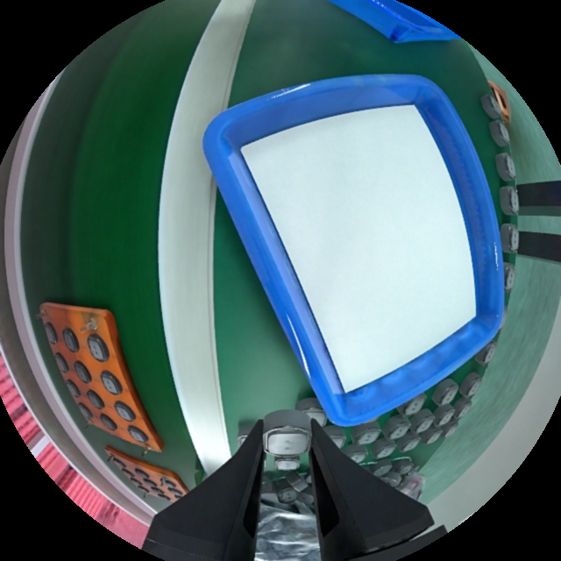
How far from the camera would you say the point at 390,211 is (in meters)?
0.11

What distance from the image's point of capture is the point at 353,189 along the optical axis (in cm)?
10.9

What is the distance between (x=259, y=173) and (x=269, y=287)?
0.213ft

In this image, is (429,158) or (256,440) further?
(429,158)

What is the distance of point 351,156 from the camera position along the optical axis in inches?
4.14

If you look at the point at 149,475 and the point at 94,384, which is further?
the point at 149,475

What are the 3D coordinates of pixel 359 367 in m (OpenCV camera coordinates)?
(0.056, 0.062, 0.132)

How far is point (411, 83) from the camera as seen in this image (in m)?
0.07

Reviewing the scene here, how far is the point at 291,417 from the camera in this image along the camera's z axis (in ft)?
0.27

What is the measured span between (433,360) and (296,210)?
15.2 cm

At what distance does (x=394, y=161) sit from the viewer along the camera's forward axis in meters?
0.10

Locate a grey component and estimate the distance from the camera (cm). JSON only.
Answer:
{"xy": [290, 433], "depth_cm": 7.6}

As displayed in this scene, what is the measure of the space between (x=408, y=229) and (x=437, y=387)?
0.15 m

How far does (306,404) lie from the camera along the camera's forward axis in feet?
0.44

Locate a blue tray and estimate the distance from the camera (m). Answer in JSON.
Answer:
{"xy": [330, 95], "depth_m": 0.083}

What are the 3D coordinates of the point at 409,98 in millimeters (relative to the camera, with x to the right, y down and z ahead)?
(93, -131, 89)

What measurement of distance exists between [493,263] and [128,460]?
51.7 centimetres

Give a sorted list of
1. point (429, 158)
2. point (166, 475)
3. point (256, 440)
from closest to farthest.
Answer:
point (256, 440)
point (429, 158)
point (166, 475)

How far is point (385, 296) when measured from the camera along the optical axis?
0.400ft
